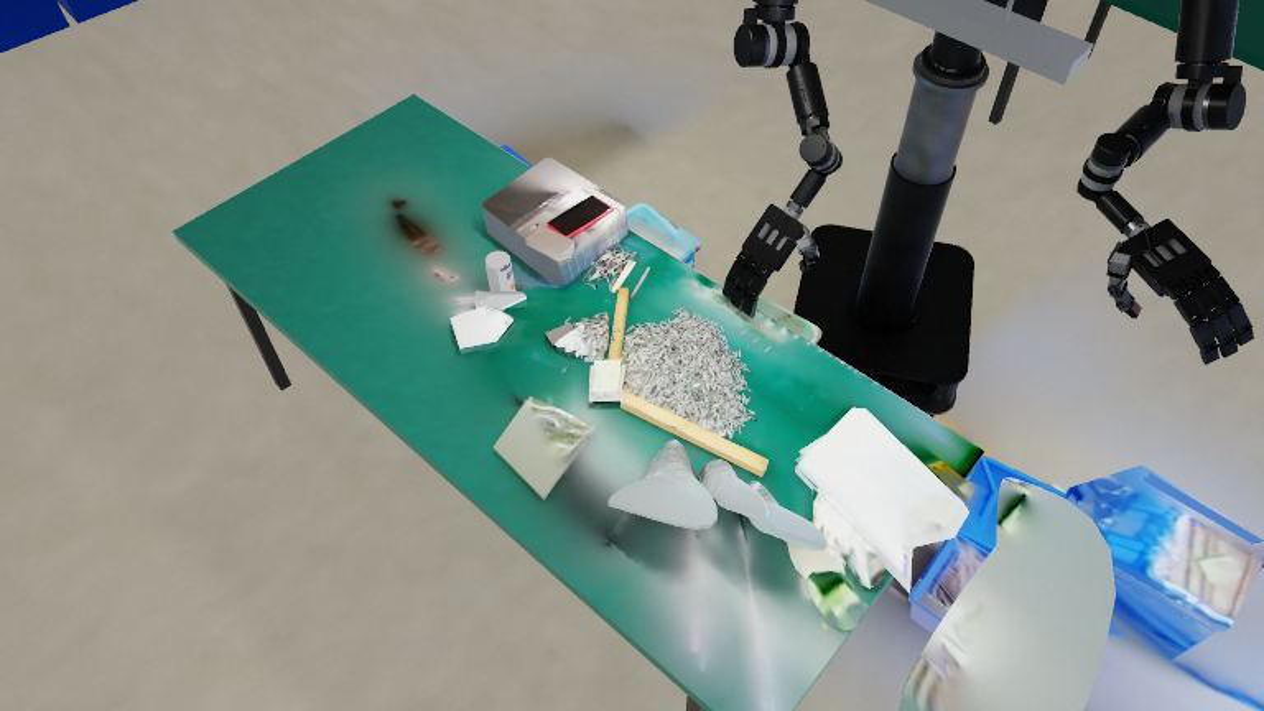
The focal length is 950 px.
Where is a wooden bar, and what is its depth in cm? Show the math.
Pixel: (715, 446)
Endpoints: (623, 399), (766, 468)
Size in pixels = √((766 - 623)² + (468 - 399)²) = 159 px
Physical size ≈ 37.7 cm
Depth = focal length · physical size / size in pixels = 950 · 37.7 / 159 = 225.3 cm
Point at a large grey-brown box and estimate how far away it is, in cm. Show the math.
Pixel: (506, 213)
Endpoints: (510, 182), (600, 253)
Size in pixels = √((600 - 510)² + (253 - 182)²) = 115 px
Physical size ≈ 33.4 cm
Depth = focal length · physical size / size in pixels = 950 · 33.4 / 115 = 275.9 cm
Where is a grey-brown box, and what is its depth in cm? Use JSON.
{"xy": [547, 241], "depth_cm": 247.4}
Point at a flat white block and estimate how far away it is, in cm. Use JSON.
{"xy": [492, 325], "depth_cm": 242.5}
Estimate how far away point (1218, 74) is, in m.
2.00
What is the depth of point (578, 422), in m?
2.24
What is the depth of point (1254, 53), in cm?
316.7
